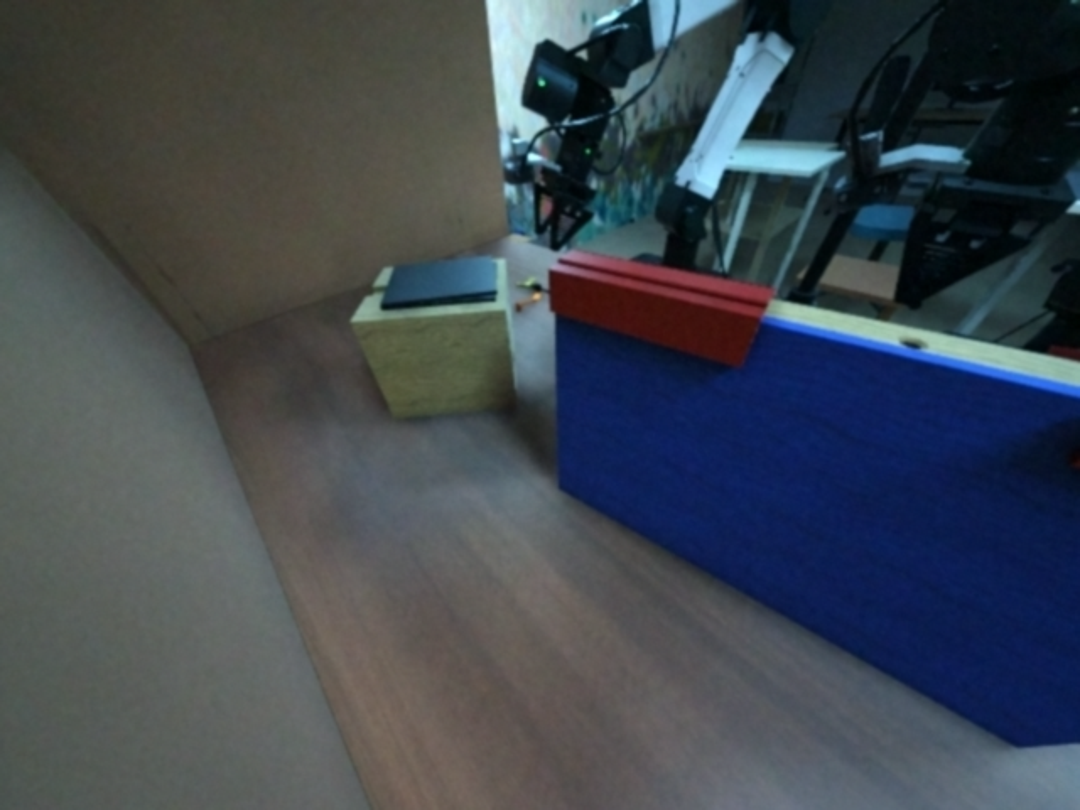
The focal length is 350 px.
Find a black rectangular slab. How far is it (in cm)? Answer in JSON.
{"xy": [466, 284], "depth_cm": 41.4}
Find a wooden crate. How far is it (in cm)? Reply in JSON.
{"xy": [405, 341], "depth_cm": 40.2}
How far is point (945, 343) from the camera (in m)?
0.149
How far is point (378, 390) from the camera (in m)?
0.531
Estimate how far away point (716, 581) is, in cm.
31.1
